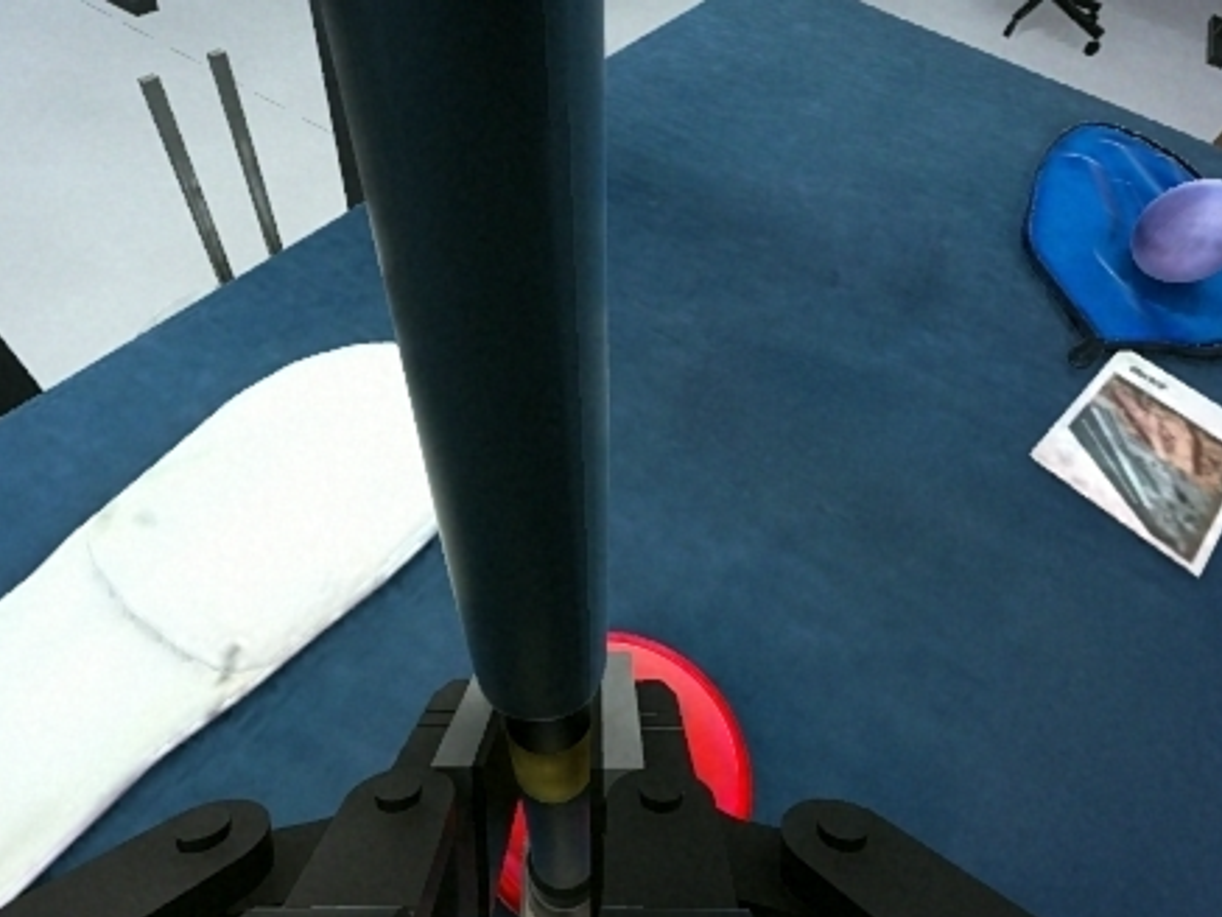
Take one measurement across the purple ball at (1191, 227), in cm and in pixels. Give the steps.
Real size ≈ 6.1 cm
Edge pixels: (1171, 187), (1214, 273)
Size in pixels = sqrt((1214 - 1171)^2 + (273 - 187)^2) = 96 px
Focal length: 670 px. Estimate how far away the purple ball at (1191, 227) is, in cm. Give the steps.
Distance from the camera = focal length * real size / size in pixels = 670 * 6.1 / 96 = 42.6 cm
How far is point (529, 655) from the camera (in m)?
0.069
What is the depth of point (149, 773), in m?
0.207
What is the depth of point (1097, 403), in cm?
37.4
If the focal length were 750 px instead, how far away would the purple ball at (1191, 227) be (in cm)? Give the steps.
Distance from the camera = focal length * real size / size in pixels = 750 * 6.1 / 96 = 47.7 cm
